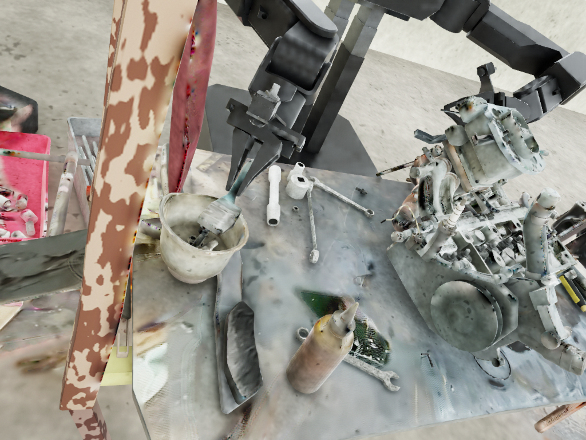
Query: How much more distant from the viewpoint is the grey carburetor at (485, 162) than the brown oil bottle at (301, 376)? No need to be exact.
Result: 0.23 m.
Query: Going by depth from the camera, is the spot at pixel (73, 127) the nearer one relative to the silver socket extension at (274, 220)? Write 1 for yes and 0 for no.
Result: 0
Query: What's the distance to the silver wrench at (384, 377) from the camera position? No need to be exact.
Result: 0.58 m.
Query: From the silver wrench at (384, 377), how far is the spot at pixel (40, 169)? No need to be exact.
Result: 1.21 m.
Query: How far from the grey carburetor at (485, 162) is the silver socket extension at (274, 220)? No need to be exact.
Result: 0.37 m.
